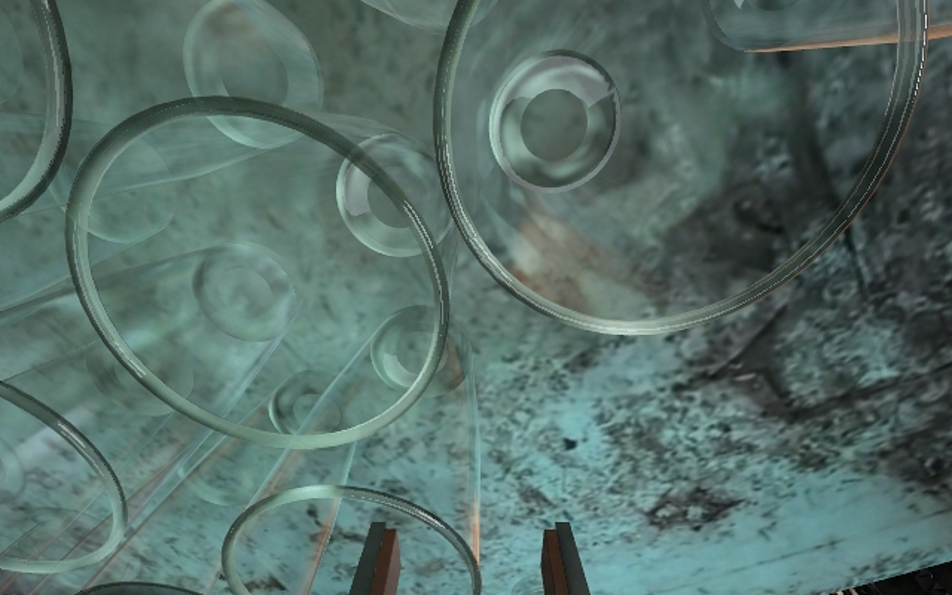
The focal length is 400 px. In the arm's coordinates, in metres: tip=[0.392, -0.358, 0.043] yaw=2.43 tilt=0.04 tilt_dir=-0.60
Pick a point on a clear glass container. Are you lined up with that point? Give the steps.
Clear glass container: pixel (268, 229)
Where the gripper would land: (476, 421)
Gap right in the picture ≈ -0.060 m
Gap up in the picture ≈ 0.074 m
Picture right, in the arm's axes = (cos(yaw), sin(yaw)) = (cos(2.43), sin(2.43)) = (-0.757, 0.653)
Picture up, in the arm's axes = (-sin(yaw), cos(yaw)) = (-0.653, -0.757)
Move = gap right × picture right + gap up × picture up = -0.060 × (-0.757, 0.653) + 0.074 × (-0.653, -0.757) = (-0.003, -0.095) m
New position = tip + move = (0.392, -0.358) + (-0.003, -0.095) = (0.389, -0.453) m
Distance to move = √((-0.003)² + (-0.095)²) = 0.095 m
Lined up (within 0.02 m)? 0.095 ≥ 0.02, so no
